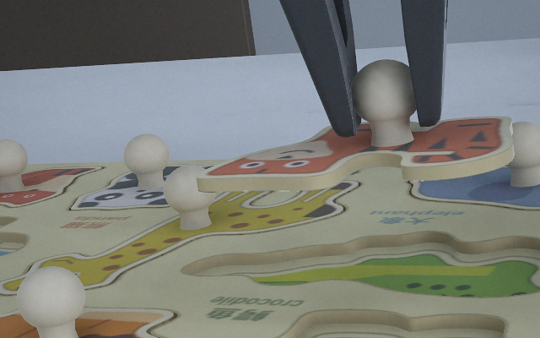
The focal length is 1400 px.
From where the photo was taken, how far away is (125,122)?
0.524 metres

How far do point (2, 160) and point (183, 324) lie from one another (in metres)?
0.152

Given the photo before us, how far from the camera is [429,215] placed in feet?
1.023

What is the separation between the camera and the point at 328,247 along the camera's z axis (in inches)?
11.83

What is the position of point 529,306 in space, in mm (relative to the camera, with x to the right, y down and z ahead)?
(45, 24, 244)

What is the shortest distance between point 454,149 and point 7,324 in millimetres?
99

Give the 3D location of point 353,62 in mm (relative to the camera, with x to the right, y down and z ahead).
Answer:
(15, -19, 250)

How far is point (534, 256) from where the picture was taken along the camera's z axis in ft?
0.919

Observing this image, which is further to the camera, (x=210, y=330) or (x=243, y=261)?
(x=243, y=261)

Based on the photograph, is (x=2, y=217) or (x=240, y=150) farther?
(x=240, y=150)

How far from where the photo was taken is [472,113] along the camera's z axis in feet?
1.471

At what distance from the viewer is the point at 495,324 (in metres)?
0.241

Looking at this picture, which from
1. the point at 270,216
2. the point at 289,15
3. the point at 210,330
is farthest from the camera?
the point at 270,216

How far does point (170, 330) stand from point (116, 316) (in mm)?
17

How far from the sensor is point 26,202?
0.384m

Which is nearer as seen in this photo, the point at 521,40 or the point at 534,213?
the point at 534,213

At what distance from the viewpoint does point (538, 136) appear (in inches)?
12.63

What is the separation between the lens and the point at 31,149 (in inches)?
19.53

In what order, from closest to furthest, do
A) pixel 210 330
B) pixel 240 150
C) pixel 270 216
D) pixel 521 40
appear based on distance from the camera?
pixel 210 330
pixel 270 216
pixel 240 150
pixel 521 40

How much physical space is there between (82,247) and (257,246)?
0.152 feet

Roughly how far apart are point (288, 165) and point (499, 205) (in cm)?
8.7

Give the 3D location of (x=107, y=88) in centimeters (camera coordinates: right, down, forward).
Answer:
(-7.2, -3.6, 62.1)

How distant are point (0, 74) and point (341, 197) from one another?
1.377ft
